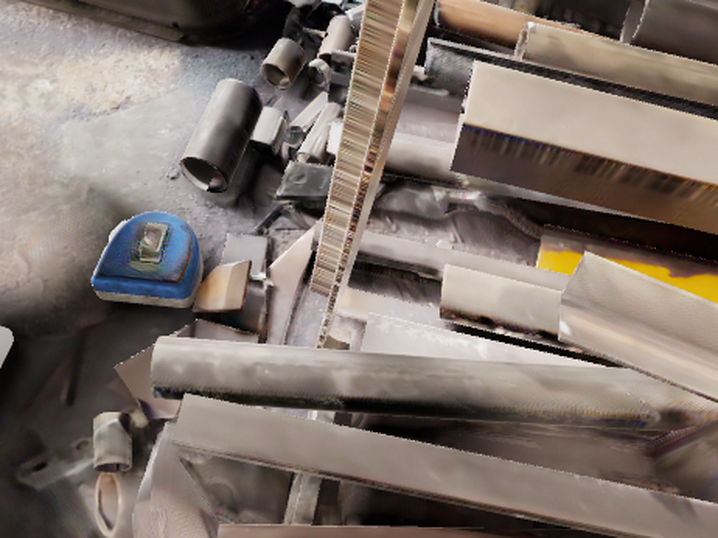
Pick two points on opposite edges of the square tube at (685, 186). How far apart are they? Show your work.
Real size ≈ 7.5 cm
Endpoints: (676, 225), (702, 116)
Apparent size = √((702 - 676)² + (225 - 116)²) = 112 px
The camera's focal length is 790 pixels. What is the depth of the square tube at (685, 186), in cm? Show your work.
Depth = focal length × real size / apparent size = 790 × 7.5 / 112 = 52.9 cm
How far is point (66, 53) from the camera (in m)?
0.596
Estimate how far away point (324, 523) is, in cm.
46.8
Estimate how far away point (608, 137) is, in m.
0.488
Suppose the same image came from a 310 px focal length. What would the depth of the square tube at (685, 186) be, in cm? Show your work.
Depth = focal length × real size / apparent size = 310 × 7.5 / 112 = 20.8 cm
